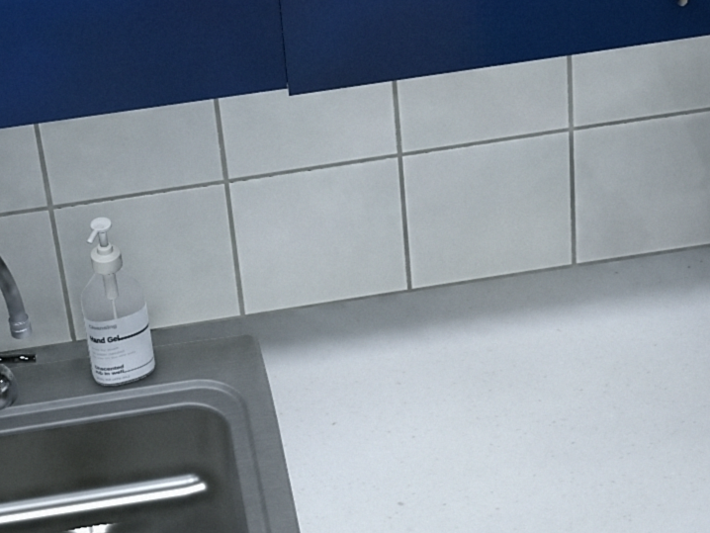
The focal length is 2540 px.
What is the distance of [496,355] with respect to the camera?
295.0 cm

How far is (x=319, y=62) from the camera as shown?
238.2 centimetres

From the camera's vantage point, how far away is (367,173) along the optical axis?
2.93 meters

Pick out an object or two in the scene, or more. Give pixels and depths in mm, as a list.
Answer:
- clear pump soap bottle [116,362]: 2919 mm

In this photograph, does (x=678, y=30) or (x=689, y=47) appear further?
(x=689, y=47)

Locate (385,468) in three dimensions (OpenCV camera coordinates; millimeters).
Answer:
(33, 223, 2812)

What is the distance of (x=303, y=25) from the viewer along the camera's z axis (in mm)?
2354

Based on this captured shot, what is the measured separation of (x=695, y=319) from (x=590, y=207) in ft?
0.60

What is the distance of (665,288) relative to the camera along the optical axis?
3027 mm

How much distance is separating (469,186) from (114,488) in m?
0.55

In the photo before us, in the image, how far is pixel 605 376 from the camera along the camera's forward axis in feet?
9.54

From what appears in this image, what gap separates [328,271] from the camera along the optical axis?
3012 mm

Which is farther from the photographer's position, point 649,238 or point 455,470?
point 649,238

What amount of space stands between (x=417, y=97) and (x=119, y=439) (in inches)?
20.68

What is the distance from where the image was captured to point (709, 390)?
287.9 cm

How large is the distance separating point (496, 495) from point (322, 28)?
0.65m

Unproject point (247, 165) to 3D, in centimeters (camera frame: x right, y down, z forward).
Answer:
(-12.3, -11.5, 290.0)

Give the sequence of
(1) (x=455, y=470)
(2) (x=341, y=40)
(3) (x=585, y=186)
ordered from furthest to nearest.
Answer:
(3) (x=585, y=186)
(1) (x=455, y=470)
(2) (x=341, y=40)
